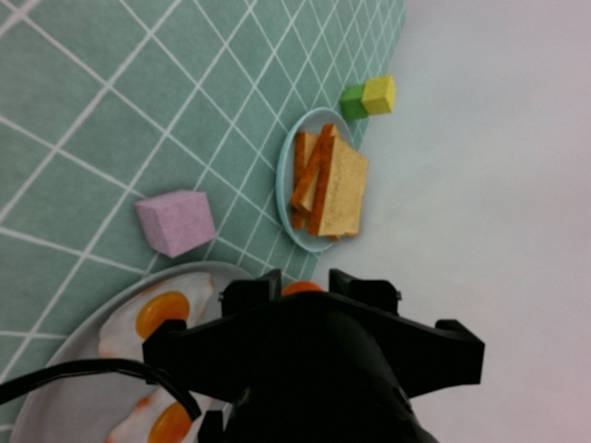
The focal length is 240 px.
Input: How far does the arm still need to advance before the fingertips are even with the yellow cube @ [384, 99] in mm?
Output: About 154 millimetres
Input: How far ahead of the fingertips, along the approach axis, is the brown bread slice @ [347, 188] in mm?
Output: About 126 millimetres
Input: What lateral and vertical jog brings the TCP onto the line toward the yellow cube @ [384, 99] in mm?
Output: Right: 110 millimetres, up: 190 millimetres
Input: If the end effector wanted to touch the green cube @ [351, 102], how should it shift along each of its own axes in mm?
Output: Right: 74 millimetres, up: 196 millimetres, forward: 184 millimetres
Input: which way to nudge the arm for the brown bread slice @ [347, 188], left or right
Output: Right
Input: Pixel [208, 8] sits on which side of the fingers, left or right?
Output: Left
Input: Should the hand be moved left or right to match up with pixel [528, 286]?
Output: Right
Input: how far are the fingertips from pixel [460, 250] in mm?
Output: About 216 millimetres
